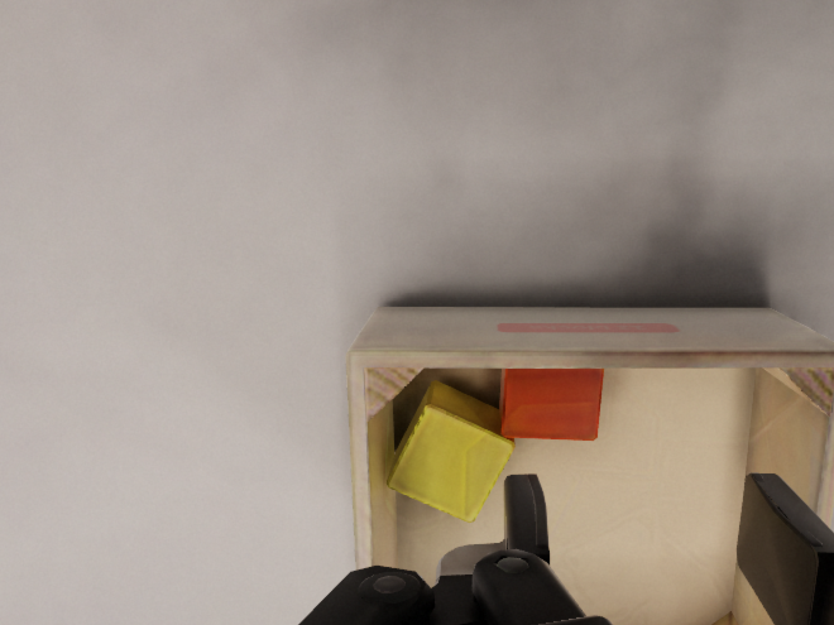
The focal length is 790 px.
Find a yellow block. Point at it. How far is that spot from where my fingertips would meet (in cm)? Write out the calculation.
Where the fingertips would meet: at (636, 513), depth: about 16.8 cm
Yellow block: at (434, 461), depth: about 24.0 cm
Forward = object depth - fingertip depth = 24.0 - 16.8 = 7.2 cm
Right of the fingertips: about -4.9 cm
Down from the fingertips: about -0.4 cm
Total distance = sqrt(forward^2 + right^2 + down^2) = sqrt(7.2^2 + (-4.9)^2 + (-0.4)^2) = 8.7 cm
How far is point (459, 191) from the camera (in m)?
0.249
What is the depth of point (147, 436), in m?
0.269
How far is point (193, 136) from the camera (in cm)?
24.2
